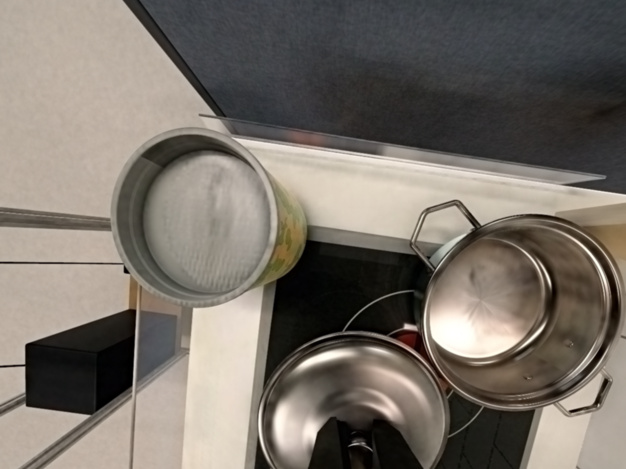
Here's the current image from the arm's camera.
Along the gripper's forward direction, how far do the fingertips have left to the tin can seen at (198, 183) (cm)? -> Roughly 0.5 centimetres.
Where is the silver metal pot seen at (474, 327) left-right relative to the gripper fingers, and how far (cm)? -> Right: 8.1 centimetres.
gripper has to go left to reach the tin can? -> Yes.
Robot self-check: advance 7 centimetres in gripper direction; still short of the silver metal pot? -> No.
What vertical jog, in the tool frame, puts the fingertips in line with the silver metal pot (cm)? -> Up: 3.5 centimetres.
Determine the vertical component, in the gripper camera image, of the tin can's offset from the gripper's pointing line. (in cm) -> Up: 11.2 centimetres.
